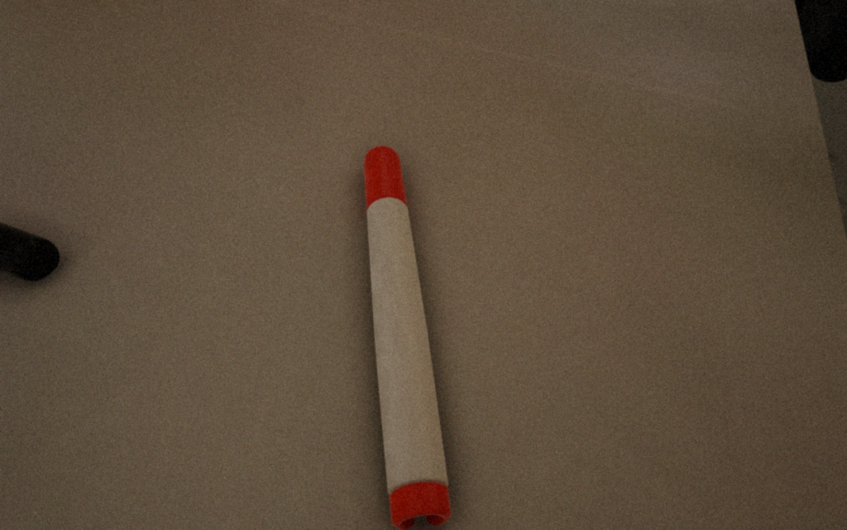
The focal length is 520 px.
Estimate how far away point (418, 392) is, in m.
0.10
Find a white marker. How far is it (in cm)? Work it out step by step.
Location: (392, 320)
Edge pixels: (377, 365), (430, 359)
Size in pixels = √((430 - 377)² + (365 - 359)²) = 53 px
Physical size ≈ 1.1 cm
Distance = focal length · physical size / size in pixels = 520 · 1.1 / 53 = 10.8 cm
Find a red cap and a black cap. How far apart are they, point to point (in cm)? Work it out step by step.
Red cap: pixel (377, 171), depth ≈ 13.9 cm
Black cap: pixel (35, 251), depth ≈ 11.7 cm
Gap in the image plane ≈ 7.8 cm
Depth gap = 13.9 - 11.7 = 2.2 cm
Total distance = √(gap in the image plane² + depth gap²) = √(7.8² + 2.2²) = 8.1 cm
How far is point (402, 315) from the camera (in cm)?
10.7
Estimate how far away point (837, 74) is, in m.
0.61
